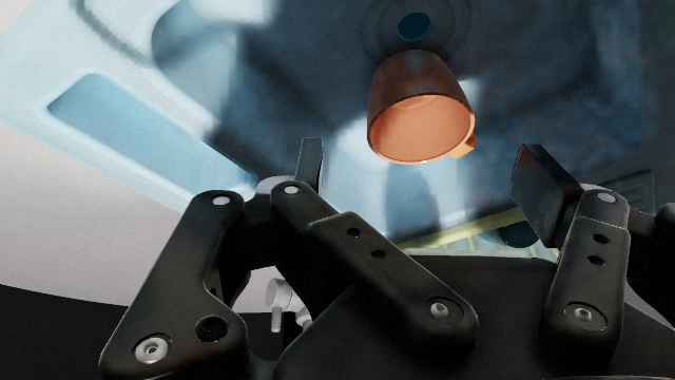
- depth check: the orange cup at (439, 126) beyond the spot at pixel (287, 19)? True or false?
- true
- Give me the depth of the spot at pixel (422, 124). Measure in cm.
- The depth is 26.7 cm.
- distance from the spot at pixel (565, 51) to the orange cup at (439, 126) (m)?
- Looks like 0.081 m.
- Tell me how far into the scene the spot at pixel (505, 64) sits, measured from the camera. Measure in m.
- 0.252 m, roughly.
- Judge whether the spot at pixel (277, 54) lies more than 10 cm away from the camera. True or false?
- true
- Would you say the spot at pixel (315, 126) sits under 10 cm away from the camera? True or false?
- false
